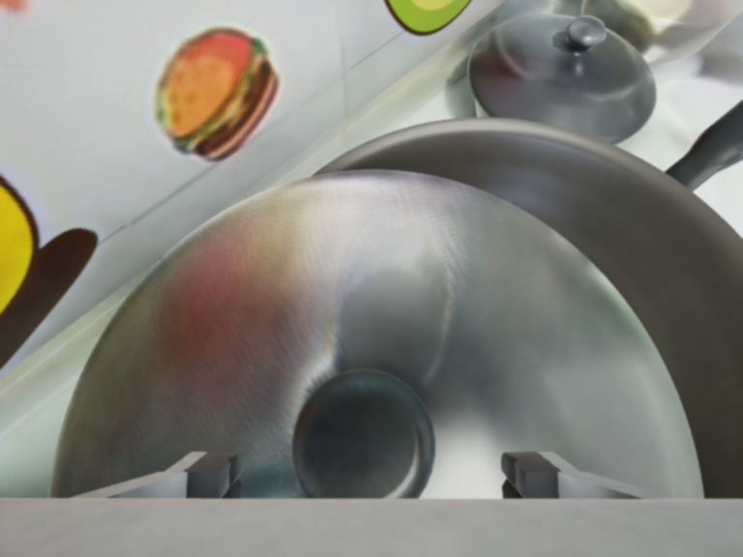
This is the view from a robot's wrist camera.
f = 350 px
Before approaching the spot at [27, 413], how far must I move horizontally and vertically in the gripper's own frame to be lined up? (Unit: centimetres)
You'd move 32.5 cm to the left and 4.0 cm down.
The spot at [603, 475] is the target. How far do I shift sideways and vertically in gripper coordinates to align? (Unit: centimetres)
To line the gripper up with the spot at [603, 475] in its own frame, it should move 10.8 cm to the right and 2.4 cm down.
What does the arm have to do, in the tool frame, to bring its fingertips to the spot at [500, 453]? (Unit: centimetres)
In the end effector's own frame, reaching the spot at [500, 453] takes a move of 5.9 cm to the right, 1.3 cm down and 5.5 cm forward.
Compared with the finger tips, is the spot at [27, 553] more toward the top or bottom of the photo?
The spot at [27, 553] is nearer the bottom of the photo than the finger tips.
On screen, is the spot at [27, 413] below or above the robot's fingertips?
The spot at [27, 413] appears above the robot's fingertips in the shot.
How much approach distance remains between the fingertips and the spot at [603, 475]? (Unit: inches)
2.4 in.
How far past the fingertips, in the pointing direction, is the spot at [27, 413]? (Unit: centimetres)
Around 23.2 cm forward.
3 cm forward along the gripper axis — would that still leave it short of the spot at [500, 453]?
yes
